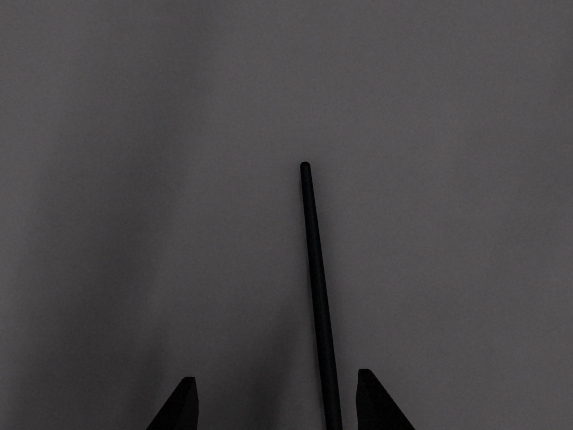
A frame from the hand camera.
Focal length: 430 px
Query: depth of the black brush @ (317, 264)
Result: 16.9 cm from the camera.
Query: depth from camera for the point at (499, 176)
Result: Approximately 17.4 cm.
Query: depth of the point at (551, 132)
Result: The camera is 17.3 cm from the point at (551, 132).
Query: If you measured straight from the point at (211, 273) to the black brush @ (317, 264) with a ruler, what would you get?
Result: approx 4.4 cm
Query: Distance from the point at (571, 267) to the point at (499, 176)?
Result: Best guess: 4.8 cm.
